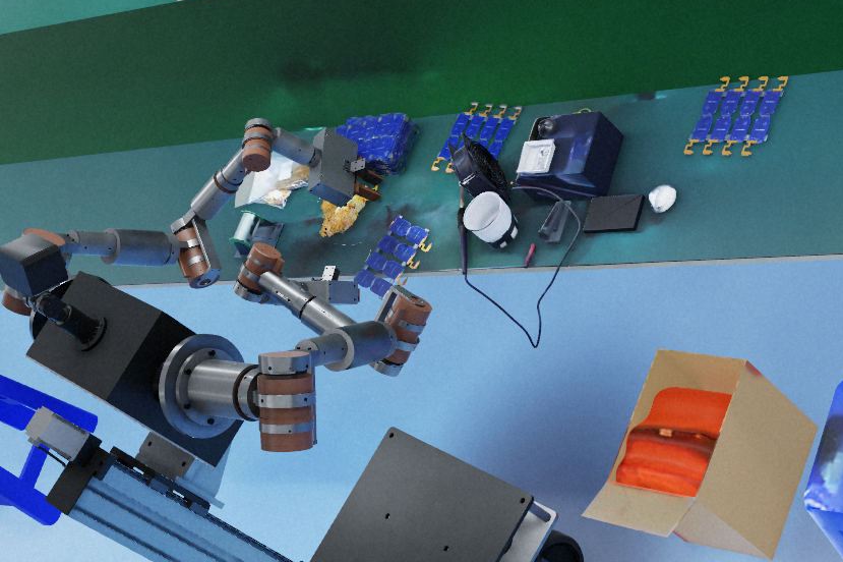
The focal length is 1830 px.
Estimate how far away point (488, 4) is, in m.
3.925
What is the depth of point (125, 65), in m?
4.655
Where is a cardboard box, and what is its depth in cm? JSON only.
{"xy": [757, 441], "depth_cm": 365.0}
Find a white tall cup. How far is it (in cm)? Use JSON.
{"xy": [487, 212], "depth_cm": 354.0}
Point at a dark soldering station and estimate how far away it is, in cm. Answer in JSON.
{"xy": [570, 170], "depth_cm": 338.5}
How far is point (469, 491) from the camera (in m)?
3.772
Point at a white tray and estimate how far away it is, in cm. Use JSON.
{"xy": [532, 158], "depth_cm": 346.1}
